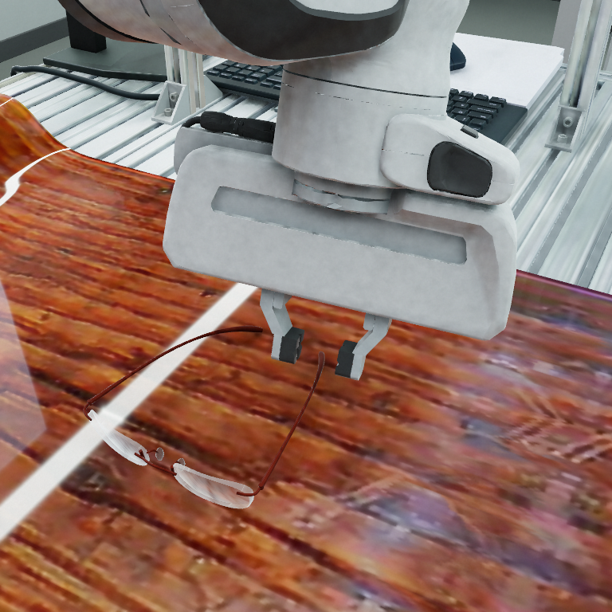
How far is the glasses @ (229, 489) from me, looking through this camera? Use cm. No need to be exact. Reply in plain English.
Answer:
The distance from the camera to the glasses @ (229, 489) is 39 centimeters.
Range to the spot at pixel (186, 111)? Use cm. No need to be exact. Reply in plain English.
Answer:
In this image, the depth of the spot at pixel (186, 111) is roughly 83 centimeters.
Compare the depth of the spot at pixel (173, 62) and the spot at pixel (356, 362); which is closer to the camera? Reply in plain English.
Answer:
Looking at the spot at pixel (173, 62) and the spot at pixel (356, 362), the camera sits closer to the spot at pixel (356, 362).
